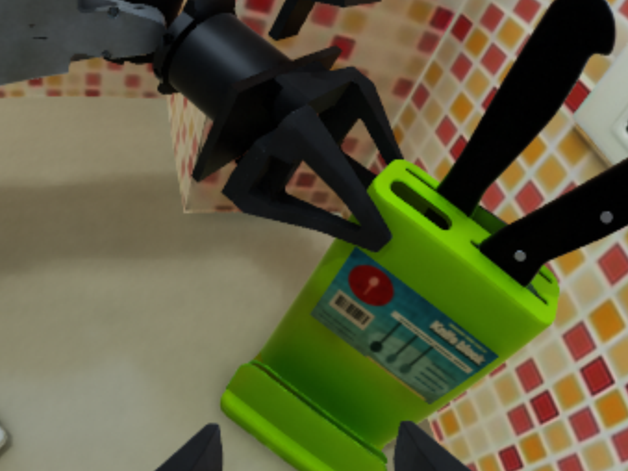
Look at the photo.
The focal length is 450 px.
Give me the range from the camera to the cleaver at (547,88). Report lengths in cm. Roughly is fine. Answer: 17
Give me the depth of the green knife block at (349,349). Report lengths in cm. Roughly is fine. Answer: 29
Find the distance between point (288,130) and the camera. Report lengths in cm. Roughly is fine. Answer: 19
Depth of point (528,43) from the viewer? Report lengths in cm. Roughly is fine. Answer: 17
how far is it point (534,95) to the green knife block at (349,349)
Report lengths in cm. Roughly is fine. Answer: 19
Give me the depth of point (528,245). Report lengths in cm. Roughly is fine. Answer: 20
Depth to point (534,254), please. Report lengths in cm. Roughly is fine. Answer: 20
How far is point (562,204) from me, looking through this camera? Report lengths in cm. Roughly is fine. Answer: 18
